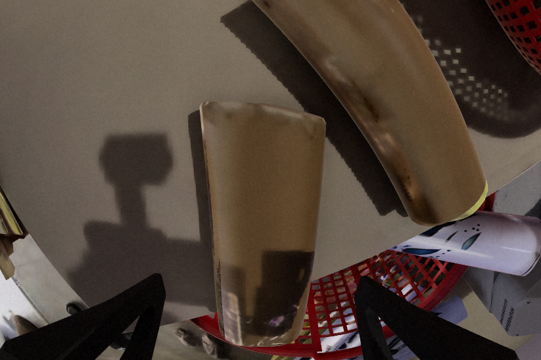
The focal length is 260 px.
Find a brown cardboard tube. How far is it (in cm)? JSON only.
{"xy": [252, 190], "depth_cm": 11.7}
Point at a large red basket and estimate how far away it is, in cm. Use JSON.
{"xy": [304, 349], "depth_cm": 39.9}
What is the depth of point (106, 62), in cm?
13.1
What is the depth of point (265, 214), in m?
0.12
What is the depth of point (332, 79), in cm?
10.8
